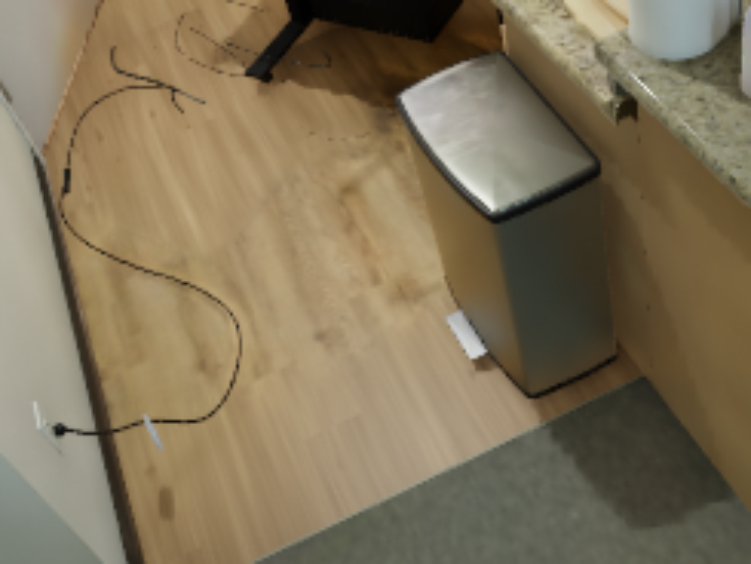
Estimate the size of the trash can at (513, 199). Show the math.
Real size: about 77.3 cm
Endpoints: (480, 55), (557, 391)
Size in pixels = sqrt((557 - 480)^2 + (391 - 55)^2) = 345 px
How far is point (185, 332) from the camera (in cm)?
269.0
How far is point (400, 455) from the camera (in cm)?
227.4
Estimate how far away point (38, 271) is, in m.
2.585
